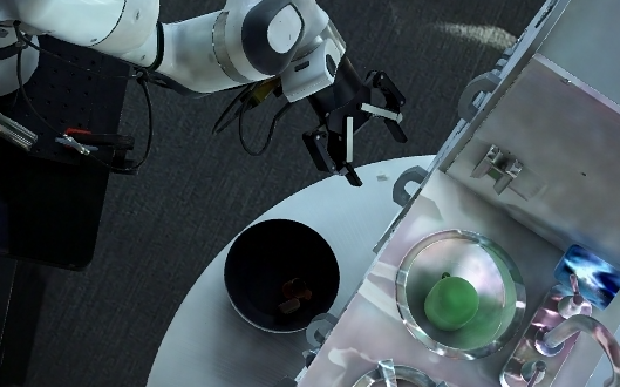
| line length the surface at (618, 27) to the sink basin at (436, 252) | 1.4 ft |
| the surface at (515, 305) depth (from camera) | 7.4 ft |
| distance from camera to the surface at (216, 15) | 7.2 ft |
